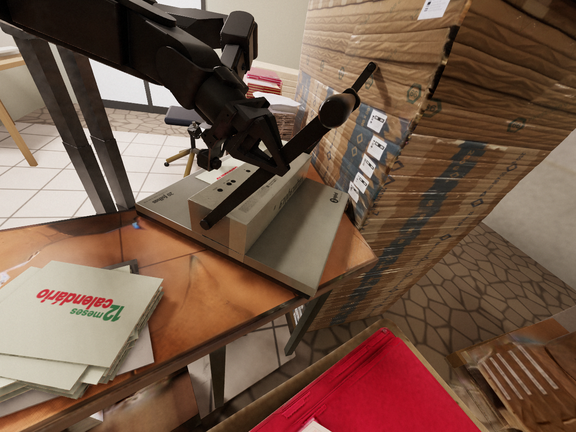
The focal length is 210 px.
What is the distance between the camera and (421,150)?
1.810ft

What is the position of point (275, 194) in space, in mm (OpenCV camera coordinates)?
(-30, -51, 496)

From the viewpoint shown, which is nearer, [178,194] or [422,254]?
[178,194]

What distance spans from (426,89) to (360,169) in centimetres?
27.0

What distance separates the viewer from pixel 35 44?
57.8 centimetres

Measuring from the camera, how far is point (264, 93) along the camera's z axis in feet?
3.698

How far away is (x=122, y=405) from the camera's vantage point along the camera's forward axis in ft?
2.531

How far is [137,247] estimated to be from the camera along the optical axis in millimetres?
481

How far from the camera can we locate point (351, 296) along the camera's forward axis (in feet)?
3.621

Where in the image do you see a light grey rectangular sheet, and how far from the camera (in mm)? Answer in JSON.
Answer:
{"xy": [142, 353], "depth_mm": 334}

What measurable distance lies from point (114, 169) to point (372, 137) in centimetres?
104.4

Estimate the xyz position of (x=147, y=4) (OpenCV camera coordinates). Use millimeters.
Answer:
(-172, -260, 257)

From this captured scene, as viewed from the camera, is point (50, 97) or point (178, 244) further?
point (50, 97)

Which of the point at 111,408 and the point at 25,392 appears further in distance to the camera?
the point at 111,408

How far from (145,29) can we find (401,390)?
0.623 m

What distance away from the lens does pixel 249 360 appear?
116.2 centimetres

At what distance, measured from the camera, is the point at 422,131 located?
1.690 feet

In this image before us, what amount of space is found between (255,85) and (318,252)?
1.258 meters
